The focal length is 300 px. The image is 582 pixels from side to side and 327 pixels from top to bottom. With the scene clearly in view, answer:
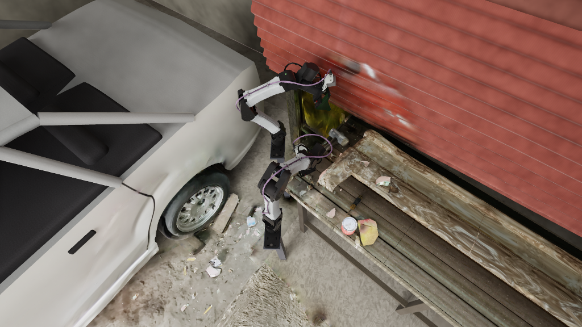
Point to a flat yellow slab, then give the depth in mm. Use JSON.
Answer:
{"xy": [370, 230], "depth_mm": 1466}

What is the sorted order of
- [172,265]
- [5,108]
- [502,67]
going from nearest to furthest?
[502,67] → [5,108] → [172,265]

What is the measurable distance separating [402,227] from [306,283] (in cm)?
82.6

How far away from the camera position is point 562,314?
1.070 m

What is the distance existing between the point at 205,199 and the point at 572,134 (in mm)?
1937

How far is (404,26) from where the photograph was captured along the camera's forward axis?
41.08 inches

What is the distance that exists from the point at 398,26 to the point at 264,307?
174.2cm

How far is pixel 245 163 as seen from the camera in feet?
8.485

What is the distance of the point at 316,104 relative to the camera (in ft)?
4.663

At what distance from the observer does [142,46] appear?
194.4 cm

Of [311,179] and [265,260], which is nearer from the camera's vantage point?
[311,179]

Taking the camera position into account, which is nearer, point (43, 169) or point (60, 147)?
point (43, 169)

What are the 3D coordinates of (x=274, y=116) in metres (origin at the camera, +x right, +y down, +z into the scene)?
(-0.155, -0.435, 2.799)

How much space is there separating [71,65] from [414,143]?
82.44 inches

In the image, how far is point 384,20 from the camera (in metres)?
1.072

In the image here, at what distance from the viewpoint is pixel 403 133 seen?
1.503m

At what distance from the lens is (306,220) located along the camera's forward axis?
1.943m

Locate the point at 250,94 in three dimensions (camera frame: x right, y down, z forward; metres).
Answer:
(-0.181, -0.307, 1.342)
